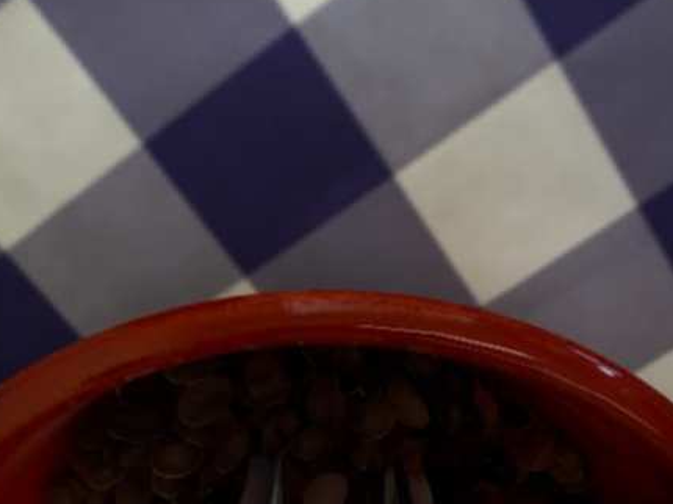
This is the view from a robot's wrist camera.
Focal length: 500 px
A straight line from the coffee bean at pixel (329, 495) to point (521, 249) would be 2.8 inches long.
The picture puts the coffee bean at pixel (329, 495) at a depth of 3.8 inches.
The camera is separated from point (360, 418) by 4.0 inches.
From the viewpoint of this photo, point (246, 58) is 4.4 inches away.
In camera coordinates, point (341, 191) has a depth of 4.7 inches.
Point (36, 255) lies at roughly 4.8 inches from the camera.
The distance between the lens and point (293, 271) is 4.9 inches.
